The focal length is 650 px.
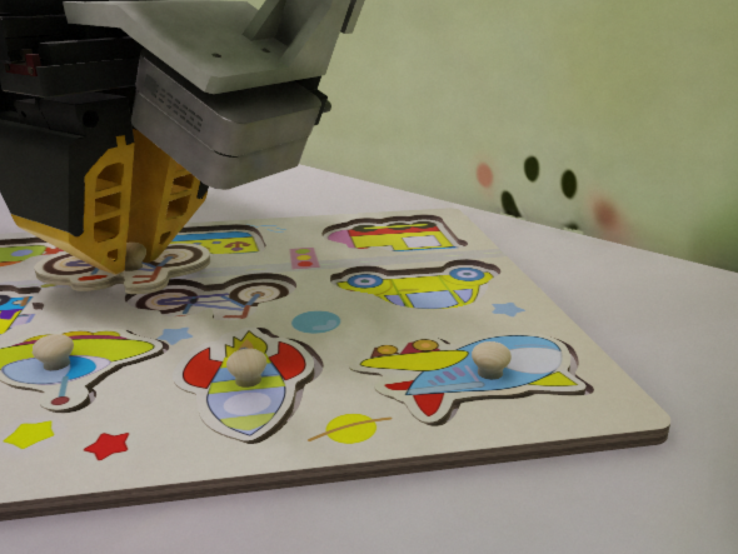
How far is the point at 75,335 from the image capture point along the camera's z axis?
0.243m

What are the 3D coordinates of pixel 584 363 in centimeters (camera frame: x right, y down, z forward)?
(7.4, 3.0, 22.1)

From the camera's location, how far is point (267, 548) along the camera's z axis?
0.511 ft

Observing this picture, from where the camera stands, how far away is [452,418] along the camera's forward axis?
19.8cm

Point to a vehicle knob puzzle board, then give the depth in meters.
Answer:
(148,443), 0.184 meters

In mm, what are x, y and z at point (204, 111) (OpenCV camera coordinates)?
(-44, -44, 175)

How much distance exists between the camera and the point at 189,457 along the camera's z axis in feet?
0.585

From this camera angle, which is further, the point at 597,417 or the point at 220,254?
the point at 220,254

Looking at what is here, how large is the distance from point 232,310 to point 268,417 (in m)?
0.085

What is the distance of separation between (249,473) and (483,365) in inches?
3.18

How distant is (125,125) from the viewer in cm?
22.4

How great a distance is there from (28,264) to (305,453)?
0.671 ft

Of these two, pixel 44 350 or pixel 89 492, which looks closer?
pixel 89 492

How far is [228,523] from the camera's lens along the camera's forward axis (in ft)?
0.536

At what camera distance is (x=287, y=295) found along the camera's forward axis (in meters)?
0.275

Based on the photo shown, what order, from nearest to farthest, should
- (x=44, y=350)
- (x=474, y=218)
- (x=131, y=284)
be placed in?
(x=44, y=350) → (x=131, y=284) → (x=474, y=218)

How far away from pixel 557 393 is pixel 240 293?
0.145 meters

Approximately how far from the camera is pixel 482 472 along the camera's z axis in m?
0.179
